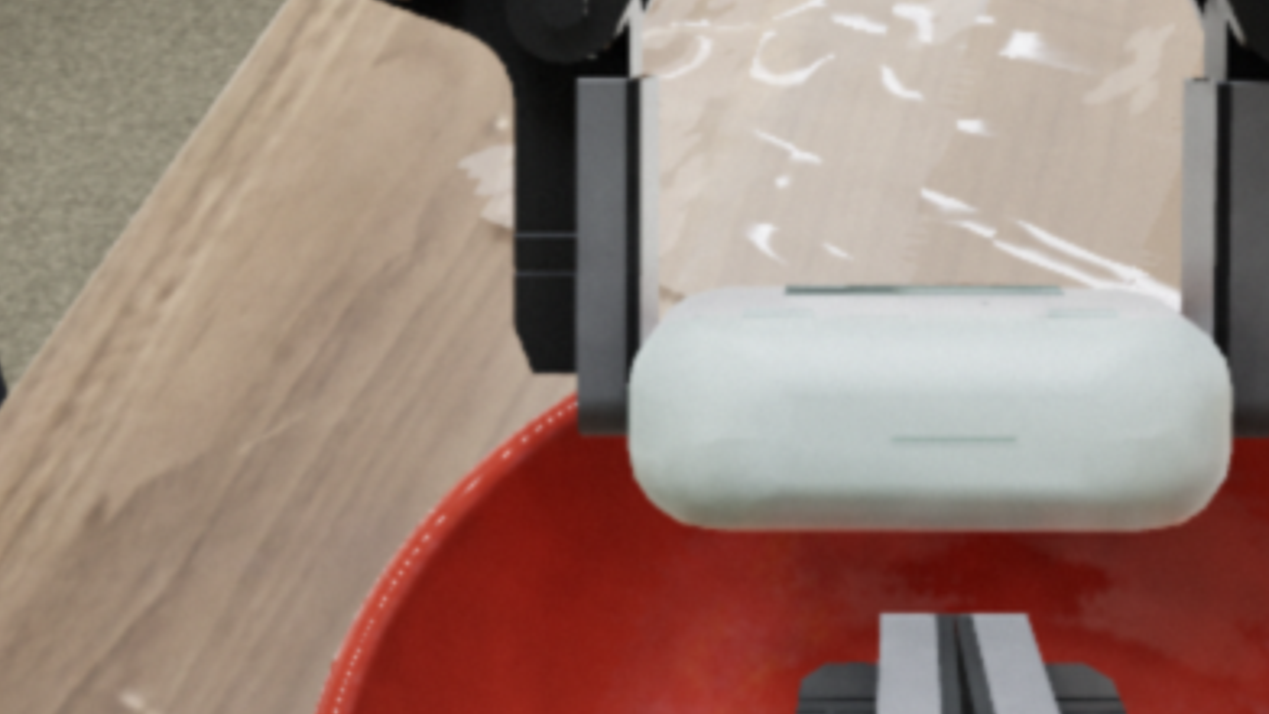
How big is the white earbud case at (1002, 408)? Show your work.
Real size ≈ 5.7 cm
Edge pixels: (630, 408), (1229, 408)
Size in pixels = 1229 − 630 = 599 px
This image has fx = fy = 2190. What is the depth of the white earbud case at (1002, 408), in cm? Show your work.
Distance from the camera = focal length × real size ÷ size in pixels = 2190 × 5.7 ÷ 599 = 20.8 cm
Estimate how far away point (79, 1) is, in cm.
199.8
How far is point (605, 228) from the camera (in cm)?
22.4
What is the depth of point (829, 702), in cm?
18.7
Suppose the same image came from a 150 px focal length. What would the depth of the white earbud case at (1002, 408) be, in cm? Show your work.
Distance from the camera = focal length × real size ÷ size in pixels = 150 × 5.7 ÷ 599 = 1.4 cm
